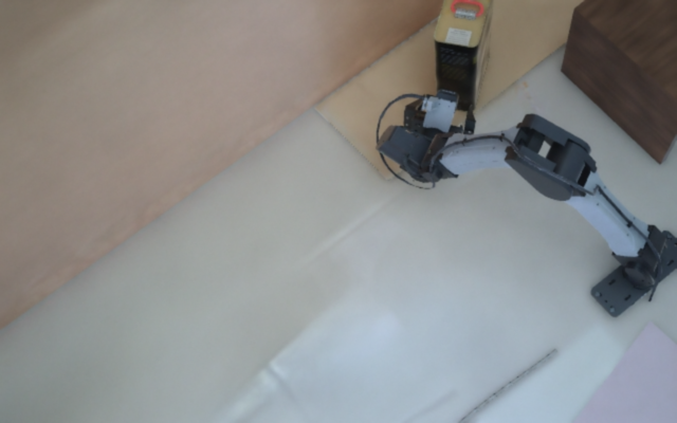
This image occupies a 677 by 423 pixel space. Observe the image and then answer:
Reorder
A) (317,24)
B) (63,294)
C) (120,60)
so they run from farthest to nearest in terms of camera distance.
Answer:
(63,294)
(317,24)
(120,60)

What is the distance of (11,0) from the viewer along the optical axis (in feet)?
3.512

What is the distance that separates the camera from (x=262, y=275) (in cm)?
162.1

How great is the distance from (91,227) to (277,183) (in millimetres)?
397

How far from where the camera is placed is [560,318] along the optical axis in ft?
4.936

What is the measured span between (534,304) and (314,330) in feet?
1.426

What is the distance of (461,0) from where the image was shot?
1511mm

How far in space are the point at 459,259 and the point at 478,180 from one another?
0.180 metres

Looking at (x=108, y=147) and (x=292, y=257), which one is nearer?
(x=108, y=147)

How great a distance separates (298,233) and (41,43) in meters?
0.672

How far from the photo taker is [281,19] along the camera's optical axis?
1464 mm

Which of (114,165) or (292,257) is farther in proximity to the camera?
(292,257)

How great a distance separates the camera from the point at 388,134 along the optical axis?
1486 mm

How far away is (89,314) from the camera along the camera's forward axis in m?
1.639

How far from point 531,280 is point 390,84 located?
540mm

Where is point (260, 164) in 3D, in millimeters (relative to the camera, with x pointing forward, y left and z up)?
(1723, 171, 104)

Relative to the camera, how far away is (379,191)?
1.659 m

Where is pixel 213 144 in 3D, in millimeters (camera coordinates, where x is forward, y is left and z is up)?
(1630, 261, 140)

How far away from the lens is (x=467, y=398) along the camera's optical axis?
4.825ft

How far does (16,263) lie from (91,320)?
204 millimetres

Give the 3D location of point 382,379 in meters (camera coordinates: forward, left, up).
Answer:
(1.505, -0.084, -0.322)

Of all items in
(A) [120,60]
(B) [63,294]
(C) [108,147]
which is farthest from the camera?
(B) [63,294]

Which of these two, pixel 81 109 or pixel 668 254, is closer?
pixel 81 109
